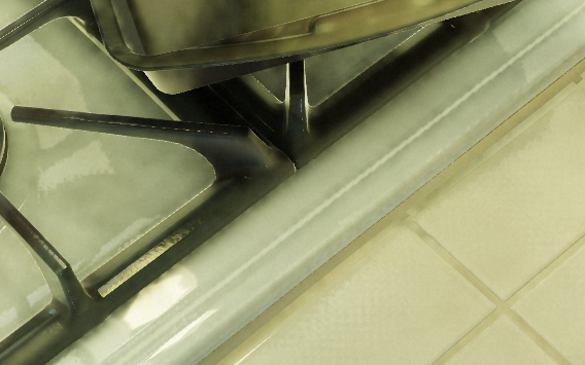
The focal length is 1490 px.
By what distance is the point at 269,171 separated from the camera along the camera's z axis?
65.3cm

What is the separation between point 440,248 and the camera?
639 millimetres

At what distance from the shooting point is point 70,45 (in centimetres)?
74.2

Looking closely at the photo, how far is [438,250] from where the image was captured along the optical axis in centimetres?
63.8

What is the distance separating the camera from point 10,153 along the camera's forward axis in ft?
2.283

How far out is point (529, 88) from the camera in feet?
2.237

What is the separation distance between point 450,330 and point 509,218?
0.061 m

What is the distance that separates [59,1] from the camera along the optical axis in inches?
26.87

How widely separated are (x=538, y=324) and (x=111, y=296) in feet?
0.585

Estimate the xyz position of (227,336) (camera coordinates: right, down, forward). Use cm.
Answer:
(-2.7, 6.4, 61.8)

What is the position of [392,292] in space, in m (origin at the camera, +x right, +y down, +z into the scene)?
(0.042, 0.047, 0.627)

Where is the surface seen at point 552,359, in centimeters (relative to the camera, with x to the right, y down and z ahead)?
(10.7, 7.3, 61.0)

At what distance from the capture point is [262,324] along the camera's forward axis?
2.086ft

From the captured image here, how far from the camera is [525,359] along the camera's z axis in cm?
61.0

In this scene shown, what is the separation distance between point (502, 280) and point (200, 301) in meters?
0.128

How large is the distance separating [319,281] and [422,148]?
0.080 meters

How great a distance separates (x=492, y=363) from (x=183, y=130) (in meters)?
0.165

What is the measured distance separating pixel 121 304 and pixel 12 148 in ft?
0.375
